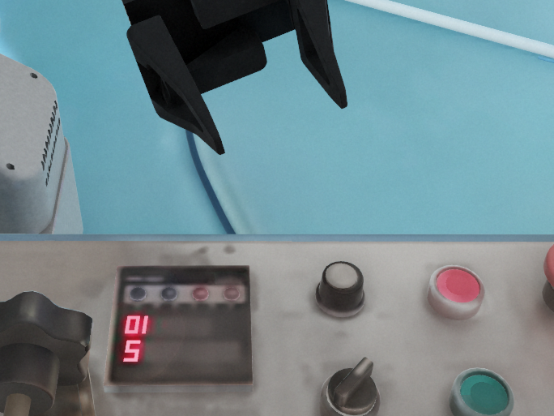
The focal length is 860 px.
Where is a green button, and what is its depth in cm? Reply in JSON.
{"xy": [484, 399], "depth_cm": 42.0}
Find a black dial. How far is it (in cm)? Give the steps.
Position in the image: (330, 296)
Endpoints: (340, 261), (340, 317)
Span in the image = 317 - 261 = 56 px
Real span ≈ 3.0 cm
Distance = focal length * real span / span in the image = 860 * 3.0 / 56 = 46.1 cm
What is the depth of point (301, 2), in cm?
45.5
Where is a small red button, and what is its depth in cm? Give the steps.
Position in the image: (453, 286)
Endpoints: (437, 279), (478, 292)
Span in the image = sqrt((478 - 437)^2 + (292 - 279)^2) = 43 px
Real span ≈ 2.3 cm
Distance = focal length * real span / span in the image = 860 * 2.3 / 43 = 46.0 cm
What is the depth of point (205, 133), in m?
0.439
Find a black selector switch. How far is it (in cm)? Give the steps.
Position in the image: (352, 383)
Endpoints: (344, 368), (366, 411)
Span in the image = sqrt((366 - 344)^2 + (411 - 368)^2) = 48 px
Real span ≈ 2.4 cm
Distance = focal length * real span / span in the image = 860 * 2.4 / 48 = 43.0 cm
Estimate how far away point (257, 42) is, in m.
0.497
